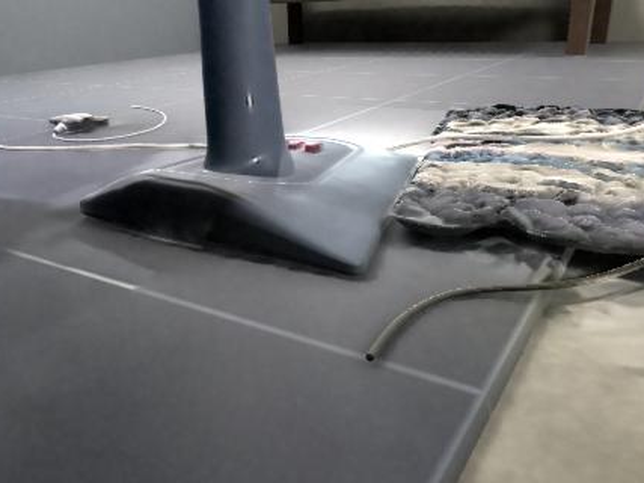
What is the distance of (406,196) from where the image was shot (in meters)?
0.525

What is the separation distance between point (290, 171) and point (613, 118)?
547 mm

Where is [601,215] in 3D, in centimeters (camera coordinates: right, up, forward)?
(22.7, 2.2, 48.8)

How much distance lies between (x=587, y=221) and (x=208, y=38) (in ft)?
1.132

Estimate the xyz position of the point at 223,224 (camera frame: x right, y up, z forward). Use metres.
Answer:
(-0.079, 0.014, 0.471)

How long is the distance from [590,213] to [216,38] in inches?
13.55

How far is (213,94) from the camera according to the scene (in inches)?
20.27

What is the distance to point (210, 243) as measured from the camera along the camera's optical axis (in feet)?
1.603

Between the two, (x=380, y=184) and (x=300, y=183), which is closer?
(x=300, y=183)

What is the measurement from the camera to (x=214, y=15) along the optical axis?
0.492m

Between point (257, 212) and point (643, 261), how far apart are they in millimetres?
273

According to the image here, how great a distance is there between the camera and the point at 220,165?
0.531 m

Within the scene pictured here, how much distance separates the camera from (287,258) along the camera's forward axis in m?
0.457

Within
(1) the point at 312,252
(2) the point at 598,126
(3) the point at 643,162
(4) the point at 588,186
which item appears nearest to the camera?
(1) the point at 312,252

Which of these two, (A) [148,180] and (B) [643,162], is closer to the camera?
(A) [148,180]

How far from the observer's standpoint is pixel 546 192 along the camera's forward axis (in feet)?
1.724

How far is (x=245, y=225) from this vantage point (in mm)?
461
